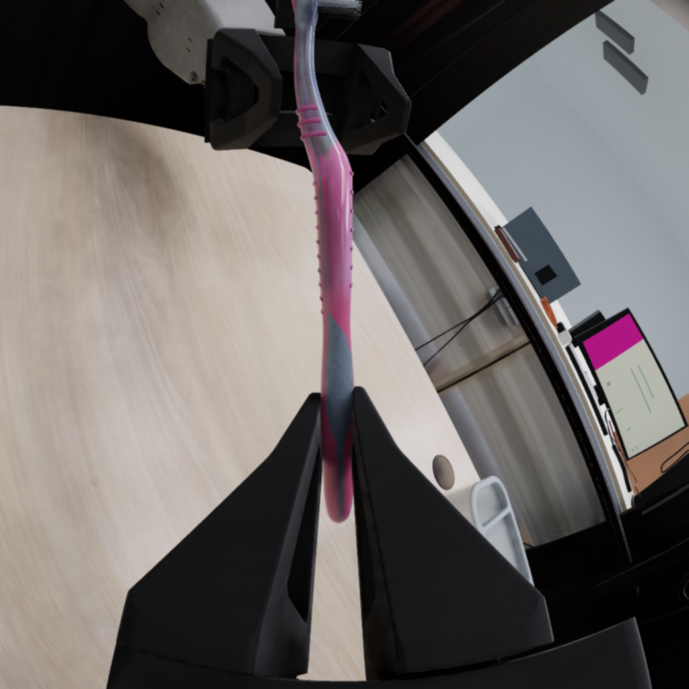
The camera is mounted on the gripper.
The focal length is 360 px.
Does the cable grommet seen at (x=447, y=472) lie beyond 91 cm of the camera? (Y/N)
N
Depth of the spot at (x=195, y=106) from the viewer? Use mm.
1126 mm
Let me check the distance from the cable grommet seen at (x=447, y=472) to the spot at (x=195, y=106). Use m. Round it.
1.50 m
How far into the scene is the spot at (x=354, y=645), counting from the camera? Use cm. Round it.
22 cm
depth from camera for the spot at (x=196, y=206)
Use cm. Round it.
35 cm
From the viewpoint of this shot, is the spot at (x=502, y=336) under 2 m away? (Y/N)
Y
